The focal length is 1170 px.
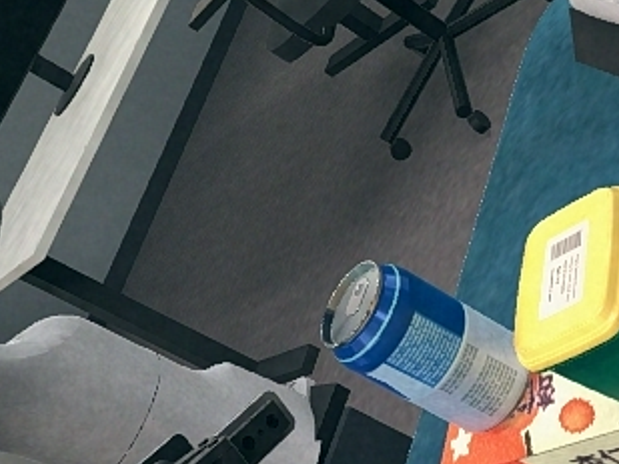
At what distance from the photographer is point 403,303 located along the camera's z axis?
0.635 meters

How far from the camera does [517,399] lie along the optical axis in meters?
0.663

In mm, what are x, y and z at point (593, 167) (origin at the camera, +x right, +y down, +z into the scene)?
(201, -46, 814)

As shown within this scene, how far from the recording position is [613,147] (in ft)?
2.638

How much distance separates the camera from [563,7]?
97.7 cm

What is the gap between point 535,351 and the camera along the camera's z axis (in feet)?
1.833

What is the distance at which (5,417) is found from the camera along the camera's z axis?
85.5 cm

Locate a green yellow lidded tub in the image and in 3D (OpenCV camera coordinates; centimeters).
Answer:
(599,299), at (13.4, 3.1, 53.3)

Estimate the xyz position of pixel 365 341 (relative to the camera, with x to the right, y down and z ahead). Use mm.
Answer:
(30, 59, 634)

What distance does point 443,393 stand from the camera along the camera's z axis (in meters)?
0.652

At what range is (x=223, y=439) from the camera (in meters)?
0.495
